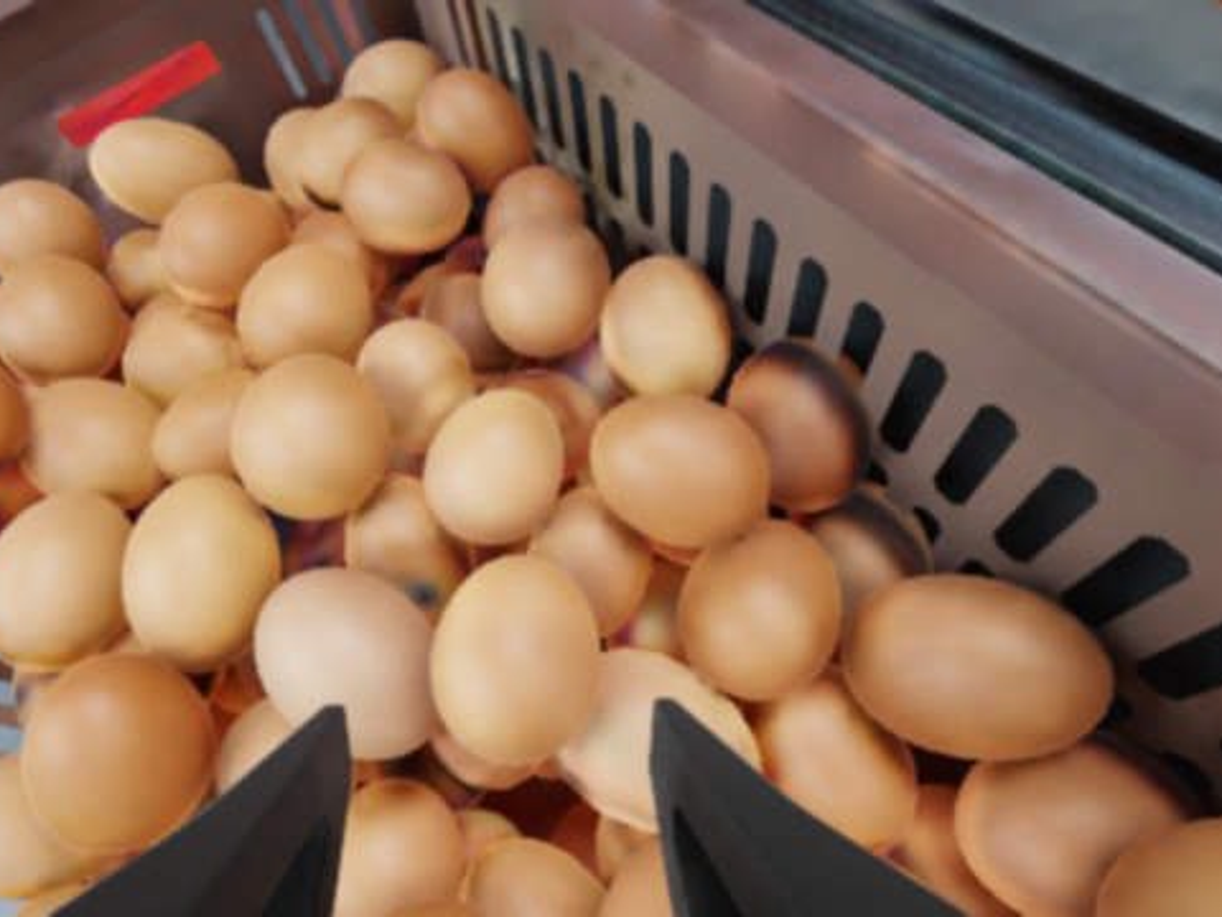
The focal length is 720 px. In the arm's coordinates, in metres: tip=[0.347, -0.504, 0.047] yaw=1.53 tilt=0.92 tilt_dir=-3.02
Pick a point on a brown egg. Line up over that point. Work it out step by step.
Brown egg: pixel (533, 650)
Where the gripper would land: (573, 783)
Error right in the picture ≈ -0.001 m
Error up in the picture ≈ 0.023 m
Picture right, in the arm's axes = (cos(yaw), sin(yaw)) = (cos(1.53), sin(1.53)) = (0.041, 0.999)
Picture up, in the arm's axes = (-sin(yaw), cos(yaw)) = (-0.999, 0.041)
Move = error right · picture right + error up · picture up = -0.001 · (0.041, 0.999) + 0.023 · (-0.999, 0.041) = (-0.023, 0.000) m
Goal = tip + move = (0.347, -0.504) + (-0.023, 0.000) = (0.324, -0.504) m
Distance to move = √((-0.023)² + 0.000²) = 0.023 m
Already lined up (within 0.02 m)? 0.023 ≥ 0.02, so no
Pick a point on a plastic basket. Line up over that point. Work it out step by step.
Plastic basket: pixel (1101, 309)
Where the gripper would land: (573, 783)
Error right in the picture ≈ 0.103 m
Error up in the picture ≈ 0.061 m
Picture right, in the arm's axes = (cos(yaw), sin(yaw)) = (cos(1.53), sin(1.53)) = (0.041, 0.999)
Picture up, in the arm's axes = (-sin(yaw), cos(yaw)) = (-0.999, 0.041)
Move = error right · picture right + error up · picture up = 0.103 · (0.041, 0.999) + 0.061 · (-0.999, 0.041) = (-0.057, 0.105) m
Goal = tip + move = (0.347, -0.504) + (-0.057, 0.105) = (0.290, -0.399) m
Distance to move = √((-0.057)² + 0.105²) = 0.119 m
Already lined up (within 0.02 m)? 0.119 ≥ 0.02, so no
